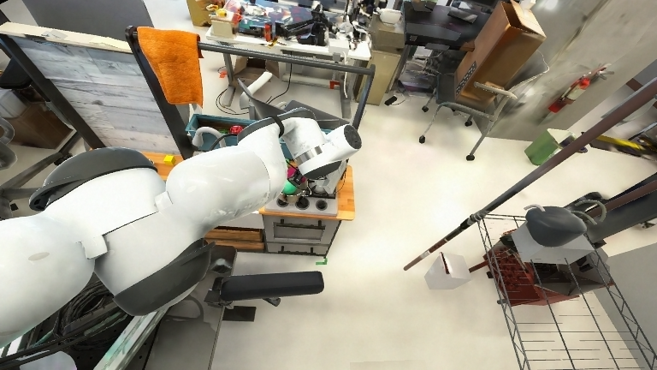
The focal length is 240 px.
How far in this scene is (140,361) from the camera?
1.790 feet

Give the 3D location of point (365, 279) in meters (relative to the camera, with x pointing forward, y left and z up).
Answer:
(1.435, -0.222, -0.564)

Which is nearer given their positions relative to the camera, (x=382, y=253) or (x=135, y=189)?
(x=135, y=189)

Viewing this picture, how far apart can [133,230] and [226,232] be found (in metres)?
0.931

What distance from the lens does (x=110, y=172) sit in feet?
0.914

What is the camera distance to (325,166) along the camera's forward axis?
1.909ft

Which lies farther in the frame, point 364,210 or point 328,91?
point 328,91

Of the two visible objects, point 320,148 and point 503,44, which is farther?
point 503,44

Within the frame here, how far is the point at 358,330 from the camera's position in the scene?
50.37 inches

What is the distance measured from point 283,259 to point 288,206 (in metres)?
0.588

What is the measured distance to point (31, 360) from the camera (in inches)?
8.90

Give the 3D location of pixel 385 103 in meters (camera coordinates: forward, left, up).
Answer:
(2.466, -0.584, 0.838)

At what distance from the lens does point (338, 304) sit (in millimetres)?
1336

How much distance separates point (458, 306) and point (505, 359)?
0.319m

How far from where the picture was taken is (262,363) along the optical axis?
1.140 meters

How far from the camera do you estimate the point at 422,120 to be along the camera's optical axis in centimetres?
241.8

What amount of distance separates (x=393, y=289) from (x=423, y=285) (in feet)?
0.628
